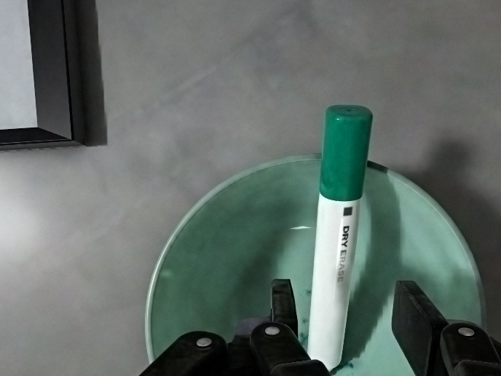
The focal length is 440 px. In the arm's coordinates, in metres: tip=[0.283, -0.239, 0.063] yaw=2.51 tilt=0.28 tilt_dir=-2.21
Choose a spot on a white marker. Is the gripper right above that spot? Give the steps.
White marker: at (342, 237)
Spot straight below the gripper: (327, 285)
Error right in the image ≈ 0.003 m
Error up in the image ≈ 0.022 m
Image right, in the arm's axes = (cos(yaw), sin(yaw)) = (cos(2.51), sin(2.51)) = (-0.807, 0.590)
Image up, in the arm's axes = (-sin(yaw), cos(yaw)) = (-0.590, -0.807)
Move = error right · image right + error up · image up = 0.003 · (-0.807, 0.590) + 0.022 · (-0.590, -0.807) = (-0.015, -0.016) m
Target = tip + move = (0.283, -0.239) + (-0.015, -0.016) = (0.268, -0.255) m
Distance to move = √((-0.015)² + (-0.016)²) = 0.022 m
Lined up (within 0.02 m)? 0.022 ≥ 0.02, so no
